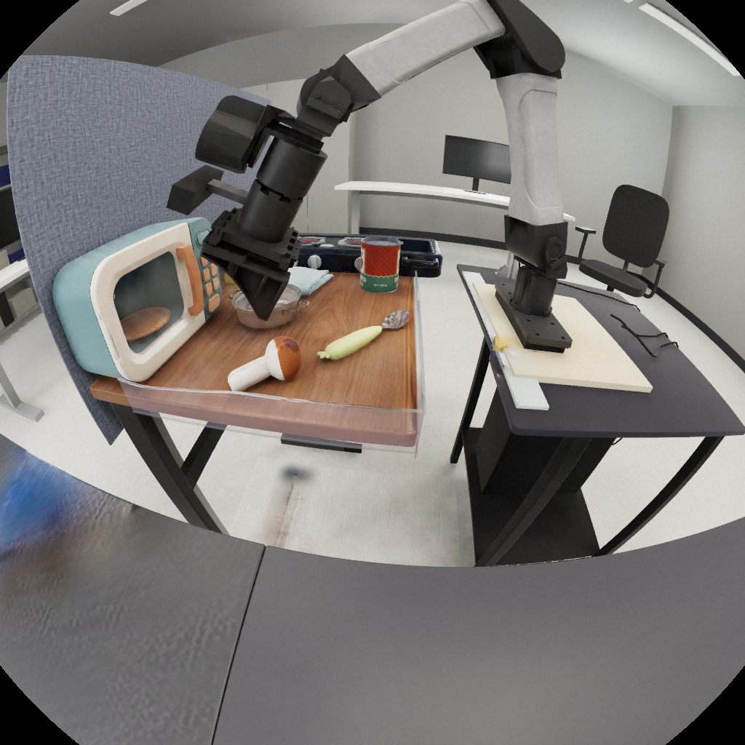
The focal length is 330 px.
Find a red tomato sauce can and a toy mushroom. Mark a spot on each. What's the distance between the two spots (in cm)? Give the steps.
Red tomato sauce can: at (386, 256), depth ≈ 49.3 cm
Toy mushroom: at (279, 353), depth ≈ 30.7 cm
Gap across the image ≈ 19.9 cm
Depth gap = 49.3 - 30.7 = 18.6 cm
Total distance = sqrt(gap across the image^2 + depth gap^2) = sqrt(19.9^2 + 18.6^2) = 27.2 cm
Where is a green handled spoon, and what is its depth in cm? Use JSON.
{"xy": [348, 341], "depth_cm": 37.3}
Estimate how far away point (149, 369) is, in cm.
32.0
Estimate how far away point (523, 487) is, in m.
0.748
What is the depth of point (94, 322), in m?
0.244
